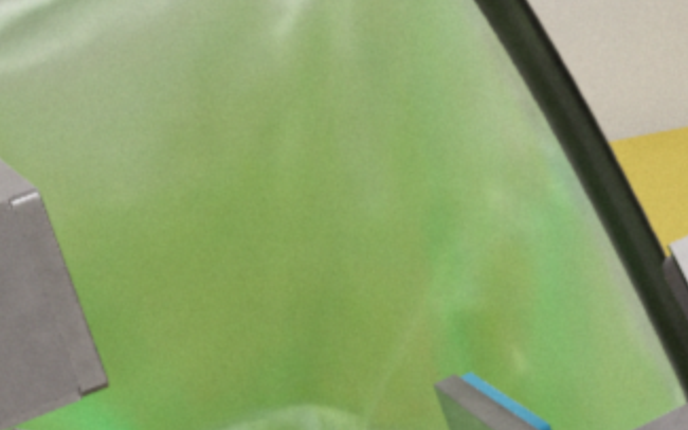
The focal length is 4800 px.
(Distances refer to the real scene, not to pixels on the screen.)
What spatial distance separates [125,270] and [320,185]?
0.182ft

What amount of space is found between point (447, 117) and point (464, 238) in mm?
31

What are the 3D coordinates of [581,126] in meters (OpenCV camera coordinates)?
(0.057, -0.021, 1.157)

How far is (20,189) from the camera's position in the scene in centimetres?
96.6

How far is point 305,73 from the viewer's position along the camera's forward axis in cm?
123.0

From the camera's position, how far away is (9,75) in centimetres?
120.6

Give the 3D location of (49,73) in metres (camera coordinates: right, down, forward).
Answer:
(-0.074, -0.036, 1.210)

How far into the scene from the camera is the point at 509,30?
1.173 metres

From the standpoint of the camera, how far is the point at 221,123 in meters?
1.239

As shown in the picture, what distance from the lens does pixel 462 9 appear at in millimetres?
1192

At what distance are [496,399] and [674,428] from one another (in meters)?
0.083

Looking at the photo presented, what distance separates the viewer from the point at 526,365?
1193 millimetres

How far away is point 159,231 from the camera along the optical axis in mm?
1249

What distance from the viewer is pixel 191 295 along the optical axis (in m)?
1.263

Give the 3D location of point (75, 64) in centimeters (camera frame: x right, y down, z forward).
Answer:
(-6.8, -3.8, 121.2)
